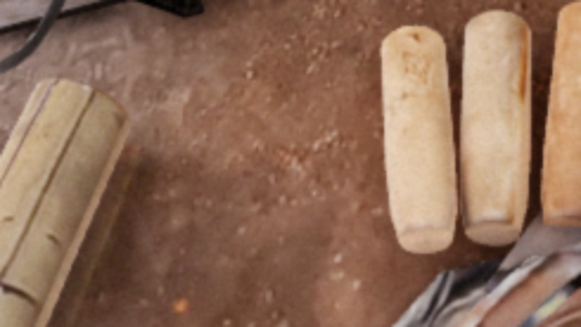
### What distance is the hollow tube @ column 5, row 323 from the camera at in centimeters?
51

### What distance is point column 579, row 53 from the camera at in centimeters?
50

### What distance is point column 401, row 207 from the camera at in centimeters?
48

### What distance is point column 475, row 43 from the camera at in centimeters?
52

